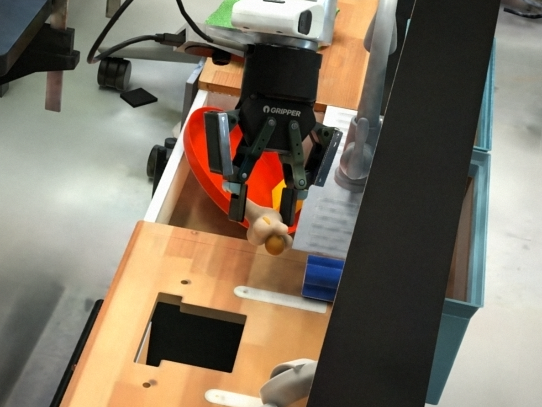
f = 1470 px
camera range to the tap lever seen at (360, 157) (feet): 5.1
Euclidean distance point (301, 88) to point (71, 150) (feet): 4.6
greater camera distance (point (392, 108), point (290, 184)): point (290, 184)
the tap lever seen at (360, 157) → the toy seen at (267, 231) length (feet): 0.7
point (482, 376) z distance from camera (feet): 7.6
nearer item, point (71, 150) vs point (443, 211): point (443, 211)
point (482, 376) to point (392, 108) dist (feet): 4.5
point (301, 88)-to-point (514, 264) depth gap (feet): 4.0
